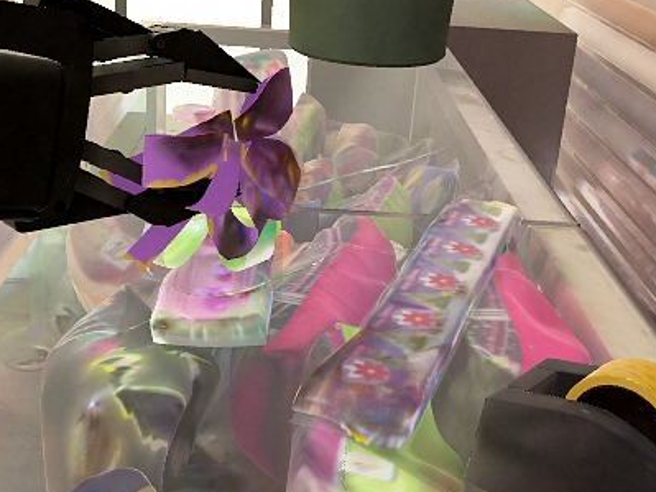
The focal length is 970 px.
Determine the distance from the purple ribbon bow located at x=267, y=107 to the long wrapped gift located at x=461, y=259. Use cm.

22.5 centimetres

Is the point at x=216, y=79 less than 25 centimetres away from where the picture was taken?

No

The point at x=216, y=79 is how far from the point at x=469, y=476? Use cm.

20.1 centimetres

